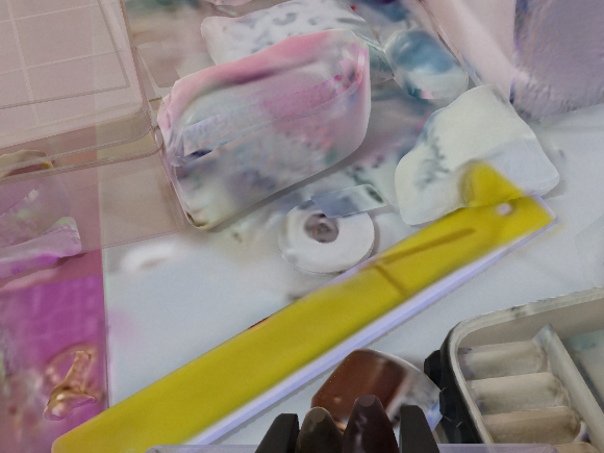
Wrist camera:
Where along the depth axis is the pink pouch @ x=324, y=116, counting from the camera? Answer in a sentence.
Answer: Along the camera's viewing axis, the pink pouch @ x=324, y=116 is 27.4cm out.
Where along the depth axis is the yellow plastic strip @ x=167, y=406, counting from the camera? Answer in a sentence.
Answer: Along the camera's viewing axis, the yellow plastic strip @ x=167, y=406 is 23.0cm out.
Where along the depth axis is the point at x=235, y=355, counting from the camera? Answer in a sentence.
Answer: Along the camera's viewing axis, the point at x=235, y=355 is 24.0cm out.
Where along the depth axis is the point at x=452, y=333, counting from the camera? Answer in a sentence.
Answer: Along the camera's viewing axis, the point at x=452, y=333 is 20.4cm out.
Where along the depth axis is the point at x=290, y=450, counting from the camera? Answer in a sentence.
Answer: Along the camera's viewing axis, the point at x=290, y=450 is 9.6cm out.
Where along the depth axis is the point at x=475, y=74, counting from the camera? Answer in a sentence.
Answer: Along the camera's viewing axis, the point at x=475, y=74 is 33.1cm out.
